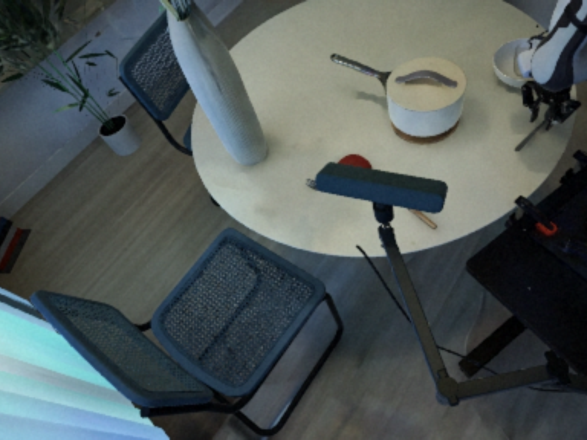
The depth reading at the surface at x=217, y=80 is 96.2 cm.
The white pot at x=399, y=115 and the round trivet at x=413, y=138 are 8.7 cm apart.
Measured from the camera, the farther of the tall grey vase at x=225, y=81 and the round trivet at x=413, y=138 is the round trivet.
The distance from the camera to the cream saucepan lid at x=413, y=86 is 107.9 cm.
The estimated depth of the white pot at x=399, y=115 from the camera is 108.7 cm.
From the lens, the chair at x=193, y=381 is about 108.6 cm away.
